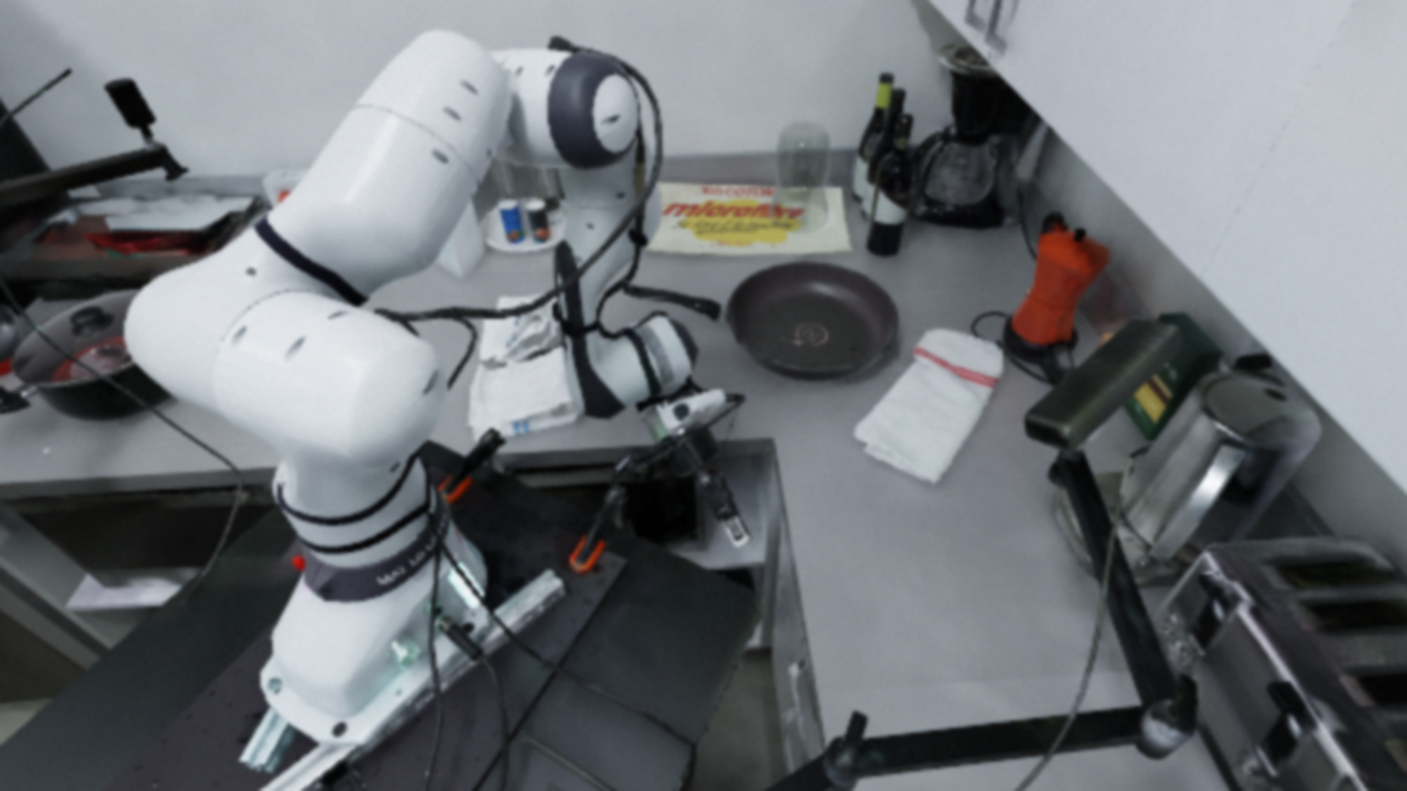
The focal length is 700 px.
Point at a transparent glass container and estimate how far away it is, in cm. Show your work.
Pixel: (806, 212)
Endpoints: (797, 233), (803, 119)
Size in pixels = √((803 − 797)² + (233 − 119)²) = 114 px
Physical size ≈ 24.1 cm
Depth = focal length × physical size / size in pixels = 700 × 24.1 / 114 = 148.0 cm
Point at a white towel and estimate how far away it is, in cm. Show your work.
Pixel: (914, 429)
Endpoints: (901, 378), (973, 427)
Size in pixels = √((973 − 901)² + (427 − 378)²) = 87 px
Physical size ≈ 14.3 cm
Depth = focal length × physical size / size in pixels = 700 × 14.3 / 87 = 115.1 cm
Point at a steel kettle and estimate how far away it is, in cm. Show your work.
Pixel: (1230, 432)
Endpoints: (1151, 556), (1280, 380)
Size in pixels = √((1280 − 1151)² + (556 − 380)²) = 218 px
Physical size ≈ 26.6 cm
Depth = focal length × physical size / size in pixels = 700 × 26.6 / 218 = 85.4 cm
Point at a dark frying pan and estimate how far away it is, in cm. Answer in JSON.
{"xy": [845, 312], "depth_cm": 136.3}
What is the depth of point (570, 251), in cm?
81.5
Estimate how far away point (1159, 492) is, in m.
0.910
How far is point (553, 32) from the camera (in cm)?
145.9
